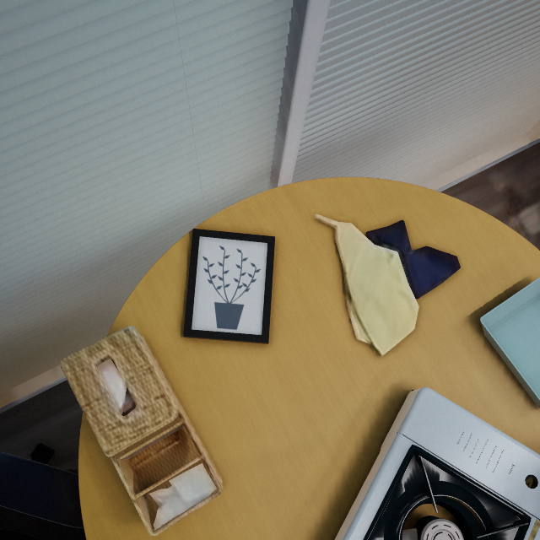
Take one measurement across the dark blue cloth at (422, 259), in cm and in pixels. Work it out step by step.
Real size ≈ 14.7 cm
Opposite edges: (393, 223), (441, 283)
Size in pixels = √((441 − 393)² + (283 − 223)²) = 77 px
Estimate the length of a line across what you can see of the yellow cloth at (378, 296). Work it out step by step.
Real size ≈ 24.3 cm
Opposite edges: (354, 225), (395, 345)
Size in pixels = √((395 − 354)² + (345 − 225)²) = 127 px
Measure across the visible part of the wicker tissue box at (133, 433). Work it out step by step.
Real size ≈ 14.3 cm
Opposite edges: (102, 450), (182, 407)
Size in pixels = √((182 − 102)² + (450 − 407)²) = 91 px
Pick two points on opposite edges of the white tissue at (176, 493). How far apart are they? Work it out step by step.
Real size ≈ 5.5 cm
Opposite edges: (168, 480), (186, 509)
Size in pixels = √((186 − 168)² + (509 − 480)²) = 34 px
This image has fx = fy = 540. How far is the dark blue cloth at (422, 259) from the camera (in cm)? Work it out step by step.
Distance from the camera = focal length × real size / size in pixels = 540 × 14.7 / 77 = 103.1 cm
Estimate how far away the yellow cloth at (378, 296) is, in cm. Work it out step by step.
Distance from the camera = focal length × real size / size in pixels = 540 × 24.3 / 127 = 103.3 cm
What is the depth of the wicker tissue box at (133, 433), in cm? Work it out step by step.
Distance from the camera = focal length × real size / size in pixels = 540 × 14.3 / 91 = 84.9 cm
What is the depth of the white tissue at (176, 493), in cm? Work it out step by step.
Distance from the camera = focal length × real size / size in pixels = 540 × 5.5 / 34 = 87.4 cm
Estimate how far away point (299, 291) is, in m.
1.025
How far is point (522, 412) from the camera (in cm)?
98.0
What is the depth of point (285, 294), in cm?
102.2
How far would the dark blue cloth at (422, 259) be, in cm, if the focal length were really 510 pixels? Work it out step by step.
Distance from the camera = focal length × real size / size in pixels = 510 × 14.7 / 77 = 97.4 cm
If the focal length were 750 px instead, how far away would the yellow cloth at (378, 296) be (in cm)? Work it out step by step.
Distance from the camera = focal length × real size / size in pixels = 750 × 24.3 / 127 = 143.5 cm
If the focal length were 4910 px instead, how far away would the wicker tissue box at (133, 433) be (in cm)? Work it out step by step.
Distance from the camera = focal length × real size / size in pixels = 4910 × 14.3 / 91 = 771.6 cm
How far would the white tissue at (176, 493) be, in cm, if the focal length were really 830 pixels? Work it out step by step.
Distance from the camera = focal length × real size / size in pixels = 830 × 5.5 / 34 = 134.3 cm
